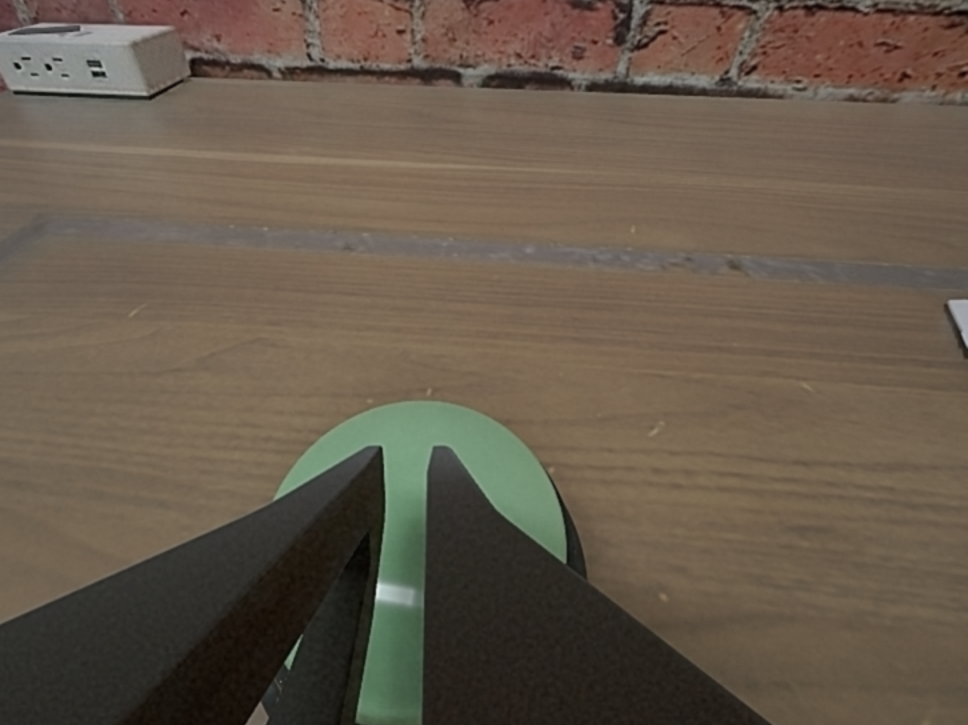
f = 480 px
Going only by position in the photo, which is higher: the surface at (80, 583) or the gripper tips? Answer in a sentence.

The gripper tips are higher in the photo.

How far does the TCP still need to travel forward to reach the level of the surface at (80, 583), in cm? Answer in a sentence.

Along the tool axis, the surface at (80, 583) sits beyond the tool tip by 3.2 centimetres.

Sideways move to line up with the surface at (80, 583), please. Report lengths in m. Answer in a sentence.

The left/right displacement of the surface at (80, 583) relative to the tool tip is 0.096 metres to the left.

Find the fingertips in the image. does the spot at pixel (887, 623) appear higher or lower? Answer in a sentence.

In the image, the spot at pixel (887, 623) appears lower than the fingertips.

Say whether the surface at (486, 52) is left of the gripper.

no

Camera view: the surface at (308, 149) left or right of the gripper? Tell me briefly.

The surface at (308, 149) is positioned to the gripper's left.

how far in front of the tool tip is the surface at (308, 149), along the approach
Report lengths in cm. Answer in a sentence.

Along where the gripper points, the separation between its tips and the surface at (308, 149) is 29.3 centimetres.

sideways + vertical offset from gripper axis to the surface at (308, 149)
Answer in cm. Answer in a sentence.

Move the gripper 9.9 centimetres to the left and 6.5 centimetres up.

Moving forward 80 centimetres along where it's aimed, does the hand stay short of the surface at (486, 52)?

no

